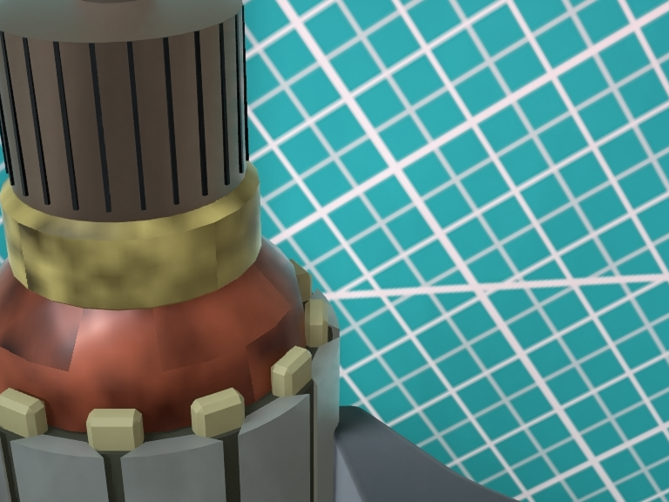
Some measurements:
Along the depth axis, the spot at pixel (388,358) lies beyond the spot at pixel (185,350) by 6 cm.
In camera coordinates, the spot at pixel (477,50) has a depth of 11 cm.
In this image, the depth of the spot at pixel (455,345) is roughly 13 cm.
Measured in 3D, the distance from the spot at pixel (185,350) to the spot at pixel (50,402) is 1 cm.
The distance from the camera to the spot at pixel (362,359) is 13 cm.
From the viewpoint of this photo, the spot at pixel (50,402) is 7 cm away.
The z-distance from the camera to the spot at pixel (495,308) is 13 cm.
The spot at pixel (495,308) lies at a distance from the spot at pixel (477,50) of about 3 cm.
